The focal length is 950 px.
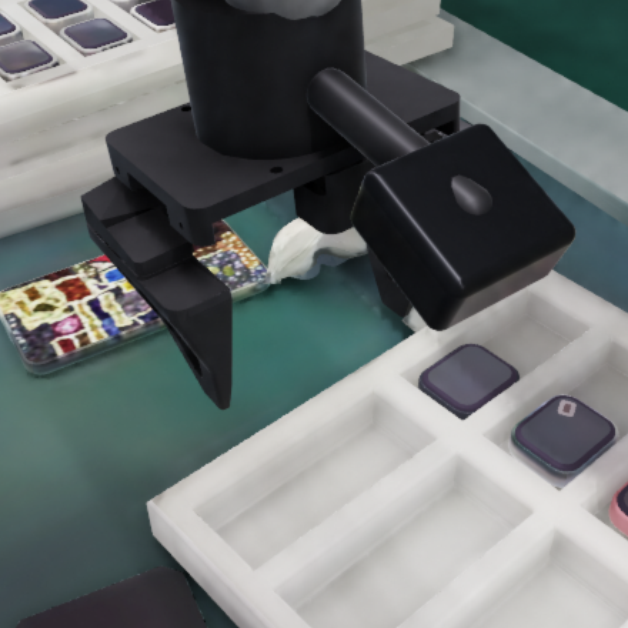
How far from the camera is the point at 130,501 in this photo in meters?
0.490

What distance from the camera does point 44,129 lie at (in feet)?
2.146

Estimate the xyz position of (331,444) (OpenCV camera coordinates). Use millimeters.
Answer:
(9, 70, 508)

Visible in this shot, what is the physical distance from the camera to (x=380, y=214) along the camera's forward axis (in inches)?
9.44

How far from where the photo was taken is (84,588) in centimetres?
45.1

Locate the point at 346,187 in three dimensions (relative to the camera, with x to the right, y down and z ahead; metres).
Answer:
(0.010, -0.039, 0.294)

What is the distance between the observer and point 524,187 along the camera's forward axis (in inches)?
9.63

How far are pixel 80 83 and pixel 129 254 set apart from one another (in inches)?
15.28

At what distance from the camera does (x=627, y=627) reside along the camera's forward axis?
0.405 m

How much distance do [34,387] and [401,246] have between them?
37.0cm

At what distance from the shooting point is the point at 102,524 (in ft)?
1.571

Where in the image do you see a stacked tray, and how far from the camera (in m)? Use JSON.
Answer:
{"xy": [93, 76], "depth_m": 0.645}

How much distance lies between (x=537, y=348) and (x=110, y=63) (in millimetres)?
344

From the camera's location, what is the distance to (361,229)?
0.251 m

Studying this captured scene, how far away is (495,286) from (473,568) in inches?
8.90

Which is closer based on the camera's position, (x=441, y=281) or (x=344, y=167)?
(x=441, y=281)

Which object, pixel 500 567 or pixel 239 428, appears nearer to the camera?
pixel 500 567
